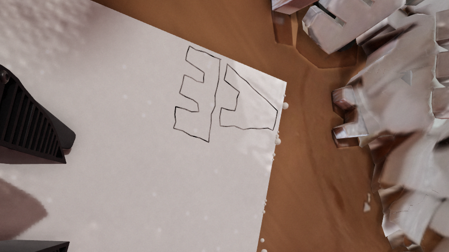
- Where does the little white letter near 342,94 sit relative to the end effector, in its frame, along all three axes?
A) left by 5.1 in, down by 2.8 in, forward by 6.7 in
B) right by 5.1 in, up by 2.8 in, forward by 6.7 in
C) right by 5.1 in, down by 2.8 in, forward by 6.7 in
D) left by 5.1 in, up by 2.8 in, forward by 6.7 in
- B)
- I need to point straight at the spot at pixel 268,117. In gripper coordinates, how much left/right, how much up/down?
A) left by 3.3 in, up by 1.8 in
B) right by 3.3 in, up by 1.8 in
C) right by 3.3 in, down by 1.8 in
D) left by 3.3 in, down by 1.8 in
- B)
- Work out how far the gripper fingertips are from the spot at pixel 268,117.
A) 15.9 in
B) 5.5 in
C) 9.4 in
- B)
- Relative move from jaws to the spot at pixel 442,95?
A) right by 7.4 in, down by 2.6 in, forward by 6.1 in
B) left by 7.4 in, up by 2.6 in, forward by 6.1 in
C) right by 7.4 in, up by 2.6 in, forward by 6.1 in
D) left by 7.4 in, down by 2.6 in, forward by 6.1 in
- C)
